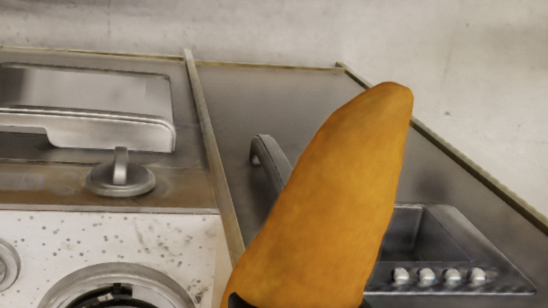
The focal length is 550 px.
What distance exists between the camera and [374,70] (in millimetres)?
1015

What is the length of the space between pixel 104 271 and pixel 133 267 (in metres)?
0.02

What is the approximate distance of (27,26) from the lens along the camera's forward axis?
0.86m

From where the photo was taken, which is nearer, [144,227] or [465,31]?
[144,227]

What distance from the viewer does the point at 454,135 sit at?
110.2cm

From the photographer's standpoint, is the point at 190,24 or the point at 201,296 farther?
the point at 190,24

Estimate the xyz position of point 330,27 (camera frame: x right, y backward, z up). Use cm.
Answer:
(9.5, -96.6, 22.0)

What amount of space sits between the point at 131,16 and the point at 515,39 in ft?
2.25

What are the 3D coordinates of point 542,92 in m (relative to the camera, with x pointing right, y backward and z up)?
(0.504, -1.103, 0.116)

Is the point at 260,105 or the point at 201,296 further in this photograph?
the point at 260,105

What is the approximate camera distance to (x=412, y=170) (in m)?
0.57

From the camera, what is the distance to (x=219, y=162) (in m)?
0.51

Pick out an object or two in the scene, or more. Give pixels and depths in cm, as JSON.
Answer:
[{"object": "orange carrot", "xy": [366, 161], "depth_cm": 12.0}]

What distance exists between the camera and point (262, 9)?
0.93 m

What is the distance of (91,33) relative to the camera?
886 mm

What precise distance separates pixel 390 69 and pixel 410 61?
0.124 feet

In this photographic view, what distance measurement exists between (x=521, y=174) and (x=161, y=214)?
0.96 metres

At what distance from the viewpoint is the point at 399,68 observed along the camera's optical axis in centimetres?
102.3
